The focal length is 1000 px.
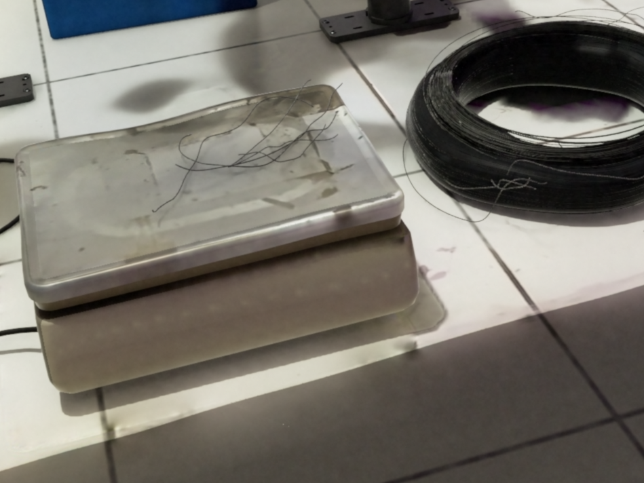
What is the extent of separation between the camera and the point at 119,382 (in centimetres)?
90.0

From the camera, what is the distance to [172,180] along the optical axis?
3.041ft

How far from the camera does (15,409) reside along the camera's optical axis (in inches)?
34.70

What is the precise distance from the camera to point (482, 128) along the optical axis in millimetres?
1073

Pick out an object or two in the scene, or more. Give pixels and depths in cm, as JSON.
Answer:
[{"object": "digital scale", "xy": [314, 292], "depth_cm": 88.5}]

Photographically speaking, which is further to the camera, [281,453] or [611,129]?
[611,129]

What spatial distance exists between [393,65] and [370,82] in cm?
5.5

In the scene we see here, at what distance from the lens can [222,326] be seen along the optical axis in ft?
2.867

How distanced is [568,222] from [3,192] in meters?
0.641

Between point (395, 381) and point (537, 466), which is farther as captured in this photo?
point (395, 381)

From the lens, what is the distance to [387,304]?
911mm

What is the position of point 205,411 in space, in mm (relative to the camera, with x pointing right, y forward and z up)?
(-100, 866, -147)

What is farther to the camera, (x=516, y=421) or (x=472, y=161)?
(x=472, y=161)

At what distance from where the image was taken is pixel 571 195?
40.21 inches

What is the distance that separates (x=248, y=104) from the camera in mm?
1022

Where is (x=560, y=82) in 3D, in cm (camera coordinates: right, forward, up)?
(30.1, 126.0, 20.1)

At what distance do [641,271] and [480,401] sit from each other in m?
0.241

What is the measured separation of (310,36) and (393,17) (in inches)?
4.85
